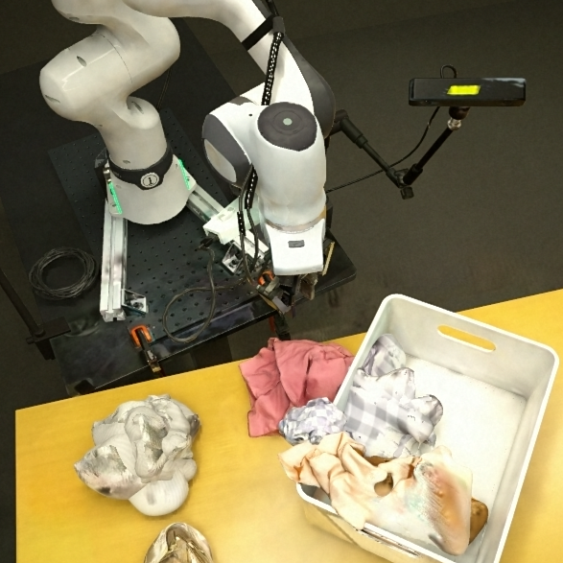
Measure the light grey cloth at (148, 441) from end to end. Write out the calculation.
Physical span ≈ 18.3 cm
Edge pixels: (121, 499), (170, 396)
Span in pixels = √((170 − 121)² + (499 − 396)²) = 114 px
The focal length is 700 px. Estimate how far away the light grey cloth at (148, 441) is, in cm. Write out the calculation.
Depth = focal length × physical span ÷ span in pixels = 700 × 18.3 ÷ 114 = 112.4 cm
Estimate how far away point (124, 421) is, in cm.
110.8
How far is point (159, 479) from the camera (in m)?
1.097
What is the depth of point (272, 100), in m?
0.862
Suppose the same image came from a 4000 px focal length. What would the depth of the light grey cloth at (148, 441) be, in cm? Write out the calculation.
Depth = focal length × physical span ÷ span in pixels = 4000 × 18.3 ÷ 114 = 642.1 cm
